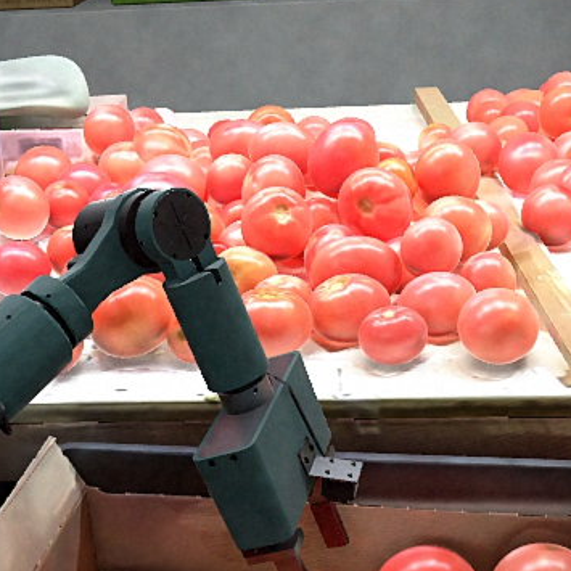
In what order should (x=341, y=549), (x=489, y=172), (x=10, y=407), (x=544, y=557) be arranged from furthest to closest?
(x=489, y=172)
(x=341, y=549)
(x=544, y=557)
(x=10, y=407)

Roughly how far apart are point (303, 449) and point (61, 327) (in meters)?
0.195

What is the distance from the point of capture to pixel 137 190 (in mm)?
771

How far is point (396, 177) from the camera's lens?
1.324 metres

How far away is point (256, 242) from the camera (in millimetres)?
1300

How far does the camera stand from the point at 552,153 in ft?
5.375

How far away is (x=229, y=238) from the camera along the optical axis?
53.80 inches

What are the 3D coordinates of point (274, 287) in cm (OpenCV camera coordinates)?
(-1.2, 0.2, 117.0)

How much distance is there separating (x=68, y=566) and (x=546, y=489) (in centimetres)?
38.4

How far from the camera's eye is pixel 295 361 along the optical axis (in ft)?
2.737

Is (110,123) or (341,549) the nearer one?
(341,549)

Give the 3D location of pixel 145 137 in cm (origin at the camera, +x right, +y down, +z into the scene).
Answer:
(-18.7, -19.7, 151.7)

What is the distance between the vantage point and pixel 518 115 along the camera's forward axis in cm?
187.0

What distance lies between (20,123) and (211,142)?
1.797 feet

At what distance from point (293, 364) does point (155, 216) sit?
6.54 inches

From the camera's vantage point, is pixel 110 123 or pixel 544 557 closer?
pixel 544 557

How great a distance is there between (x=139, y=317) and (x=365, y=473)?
1.129 feet

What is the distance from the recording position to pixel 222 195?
4.817ft

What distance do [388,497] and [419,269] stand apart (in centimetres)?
37.2

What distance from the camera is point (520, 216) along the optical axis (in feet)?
4.908

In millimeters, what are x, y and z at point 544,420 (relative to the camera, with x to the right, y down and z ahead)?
(240, 125, 1051)

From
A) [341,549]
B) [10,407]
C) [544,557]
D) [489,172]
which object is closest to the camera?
[10,407]

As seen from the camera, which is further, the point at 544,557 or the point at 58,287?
the point at 544,557
